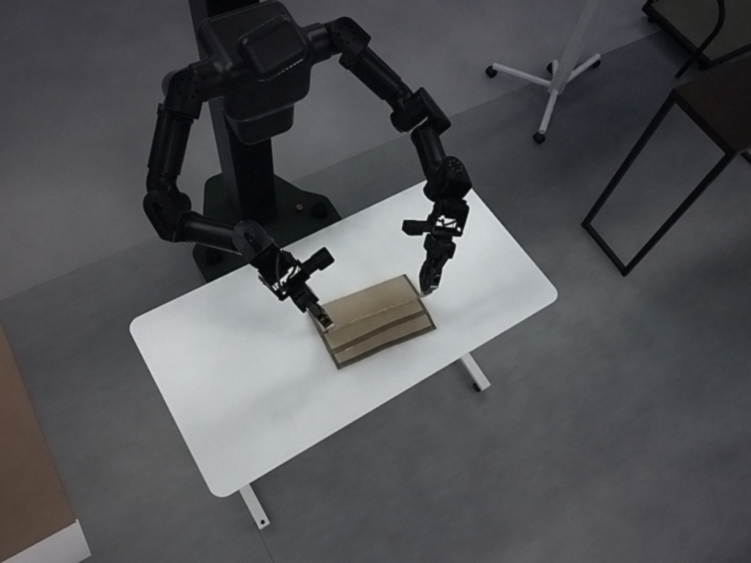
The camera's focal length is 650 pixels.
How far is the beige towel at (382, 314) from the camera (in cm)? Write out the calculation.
Physical size ~ 33.0 cm
Edges: (322, 340), (420, 299)
Apparent size = sqrt((420 - 322)**2 + (340 - 299)**2) = 106 px
Depth = focal length * physical size / apparent size = 650 * 33.0 / 106 = 202.4 cm
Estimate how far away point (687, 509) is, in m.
2.57
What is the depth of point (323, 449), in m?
2.54
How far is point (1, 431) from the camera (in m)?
2.45
